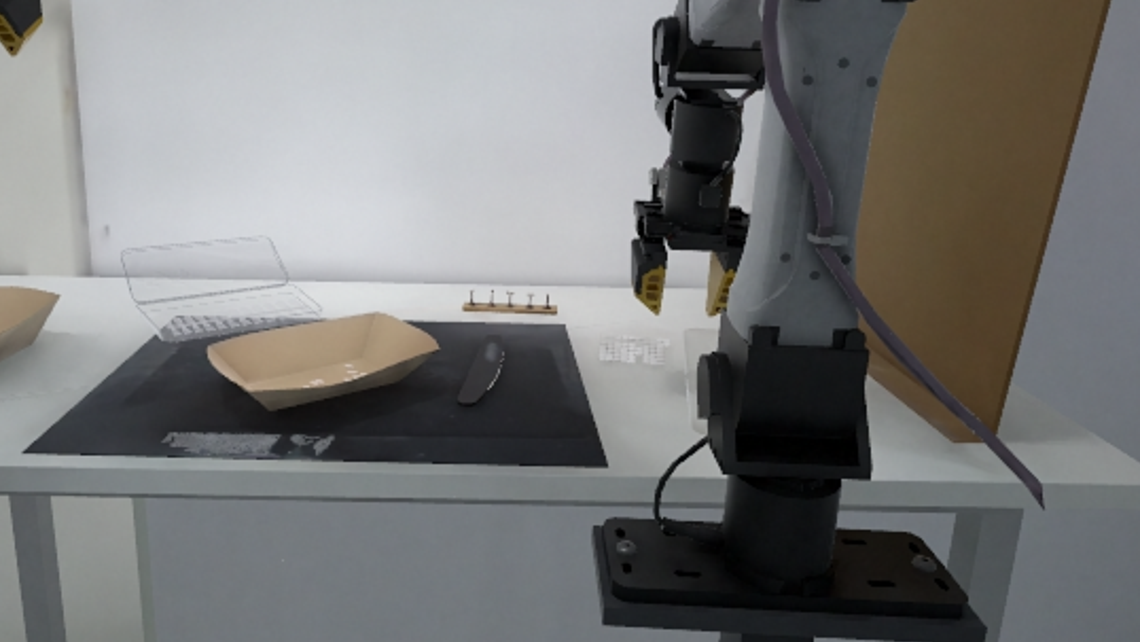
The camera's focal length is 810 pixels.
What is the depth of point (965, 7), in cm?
77.0
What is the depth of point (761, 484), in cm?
45.6
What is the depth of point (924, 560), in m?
0.48
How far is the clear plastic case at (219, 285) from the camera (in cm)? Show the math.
Real span: about 19.1 cm
Edge pixels: (131, 297), (290, 277)
Apparent span = sqrt((290 - 131)^2 + (297 - 277)^2) = 160 px
Depth = focal length * real span / apparent span = 810 * 19.1 / 160 = 96.7 cm
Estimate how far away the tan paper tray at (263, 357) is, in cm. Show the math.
Real span: about 18.6 cm
Edge pixels: (229, 379), (429, 334)
Apparent span = sqrt((429 - 229)^2 + (379 - 334)^2) = 205 px
Depth = focal length * real span / apparent span = 810 * 18.6 / 205 = 73.5 cm
